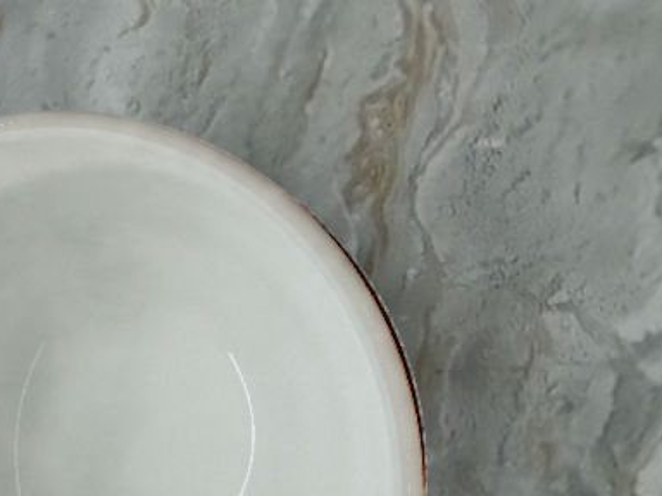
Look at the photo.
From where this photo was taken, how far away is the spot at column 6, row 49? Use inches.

9.2

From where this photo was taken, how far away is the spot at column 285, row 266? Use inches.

6.3

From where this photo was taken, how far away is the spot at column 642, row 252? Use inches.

7.8

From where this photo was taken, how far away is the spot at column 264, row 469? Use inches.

7.3

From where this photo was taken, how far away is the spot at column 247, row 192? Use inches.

5.7

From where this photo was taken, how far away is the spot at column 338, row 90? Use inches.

8.4

